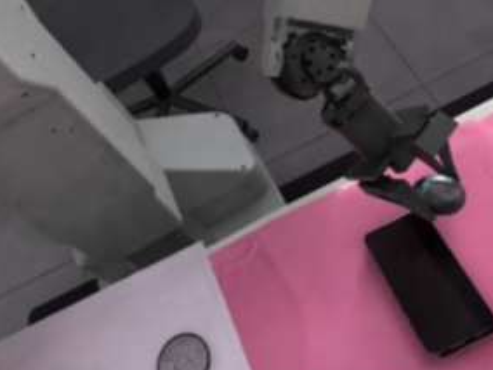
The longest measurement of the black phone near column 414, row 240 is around six inches.
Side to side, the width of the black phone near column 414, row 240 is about three inches.
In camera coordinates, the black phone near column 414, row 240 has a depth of twenty-four inches.
